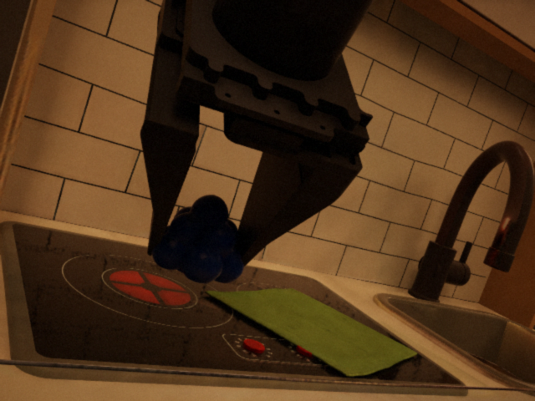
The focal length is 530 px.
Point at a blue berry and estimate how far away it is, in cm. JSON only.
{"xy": [200, 258], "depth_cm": 24.0}
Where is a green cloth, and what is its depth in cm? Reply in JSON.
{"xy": [268, 309], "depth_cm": 35.5}
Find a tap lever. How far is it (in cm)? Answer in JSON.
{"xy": [466, 251], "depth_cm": 62.0}
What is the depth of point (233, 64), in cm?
19.8
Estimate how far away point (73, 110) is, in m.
0.40
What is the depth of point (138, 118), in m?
0.43
